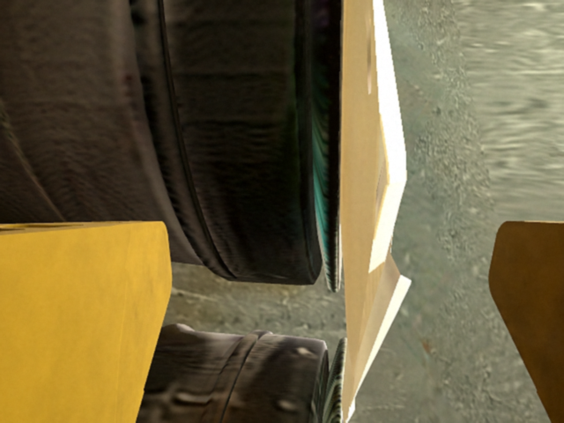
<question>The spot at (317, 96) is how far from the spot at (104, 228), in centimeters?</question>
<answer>13.1 cm</answer>
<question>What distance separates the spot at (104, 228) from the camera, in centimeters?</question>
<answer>5.6 cm</answer>
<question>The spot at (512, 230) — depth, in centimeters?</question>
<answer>7.7 cm</answer>
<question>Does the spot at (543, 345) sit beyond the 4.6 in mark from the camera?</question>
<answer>nope</answer>
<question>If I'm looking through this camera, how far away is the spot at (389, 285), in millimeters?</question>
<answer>132 mm</answer>
